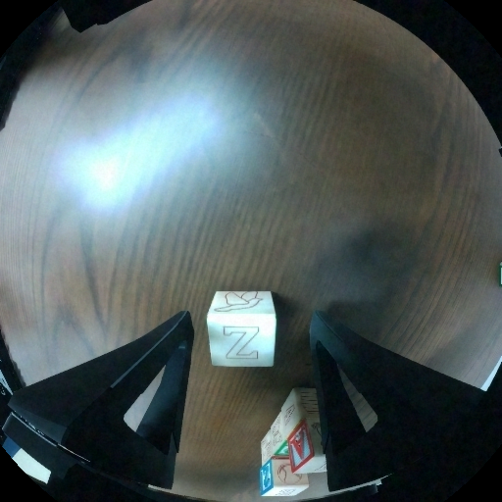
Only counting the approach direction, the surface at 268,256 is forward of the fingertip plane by 1.2 inches.
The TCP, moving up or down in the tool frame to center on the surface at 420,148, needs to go 3.5 inches up.
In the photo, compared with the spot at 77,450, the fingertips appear higher.
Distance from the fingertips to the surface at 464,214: 6.9 inches.
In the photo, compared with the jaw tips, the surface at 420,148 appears higher.
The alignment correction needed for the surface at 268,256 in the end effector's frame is 0.3 inches to the right and 0.8 inches up.
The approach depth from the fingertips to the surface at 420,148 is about 1.8 inches.
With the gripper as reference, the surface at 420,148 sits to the right.
